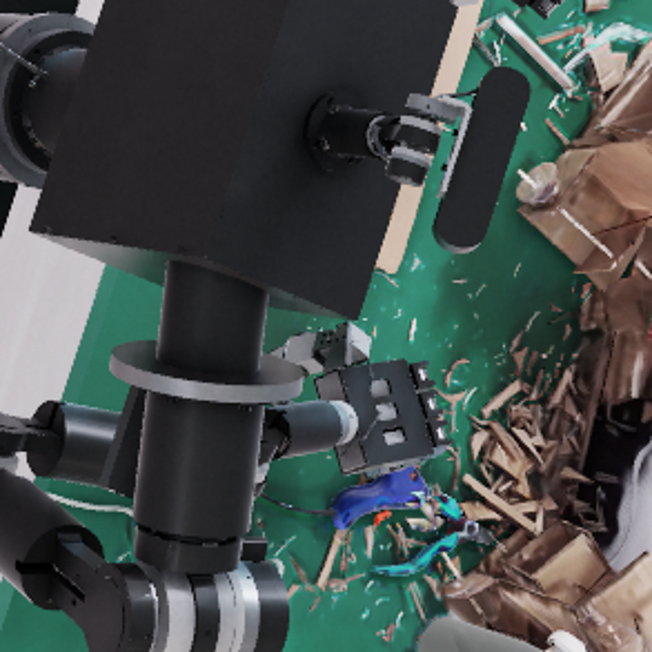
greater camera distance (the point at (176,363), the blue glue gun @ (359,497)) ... the blue glue gun @ (359,497)
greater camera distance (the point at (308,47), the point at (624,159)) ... the point at (624,159)
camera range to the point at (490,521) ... 470 cm
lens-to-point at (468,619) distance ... 468 cm
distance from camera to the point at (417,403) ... 436 cm
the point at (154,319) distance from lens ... 441 cm
